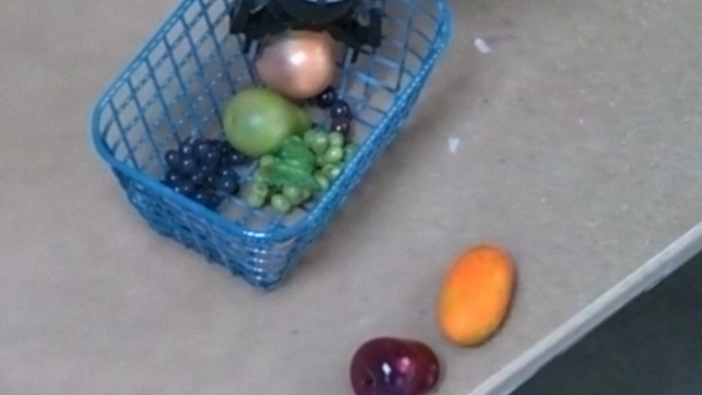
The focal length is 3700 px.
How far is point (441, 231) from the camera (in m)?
3.592
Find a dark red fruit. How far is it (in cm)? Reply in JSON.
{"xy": [376, 369], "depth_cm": 342.4}
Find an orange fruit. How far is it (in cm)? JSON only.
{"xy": [478, 304], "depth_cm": 347.8}
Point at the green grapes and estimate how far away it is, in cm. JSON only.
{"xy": [287, 174], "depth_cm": 357.1}
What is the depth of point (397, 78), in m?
3.711
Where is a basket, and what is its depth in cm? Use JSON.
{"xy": [351, 175], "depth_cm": 349.0}
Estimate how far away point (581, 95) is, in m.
3.689
